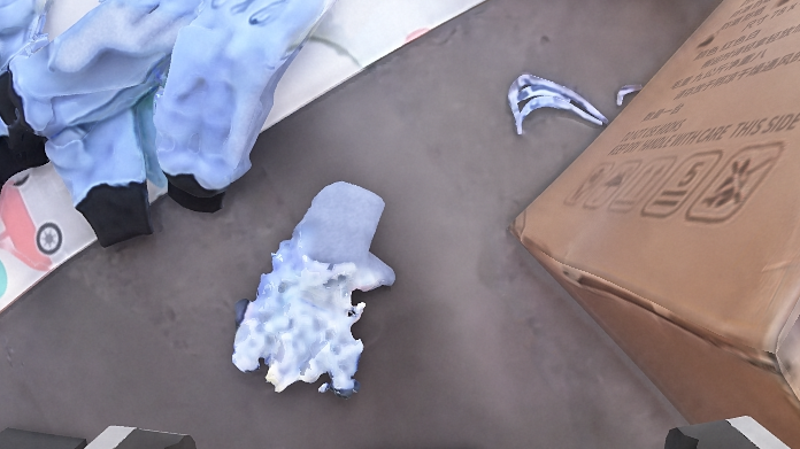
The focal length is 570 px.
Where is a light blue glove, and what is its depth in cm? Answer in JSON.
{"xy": [290, 307], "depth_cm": 55.2}
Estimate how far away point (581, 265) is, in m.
0.328
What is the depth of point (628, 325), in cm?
30.8
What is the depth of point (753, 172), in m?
0.233
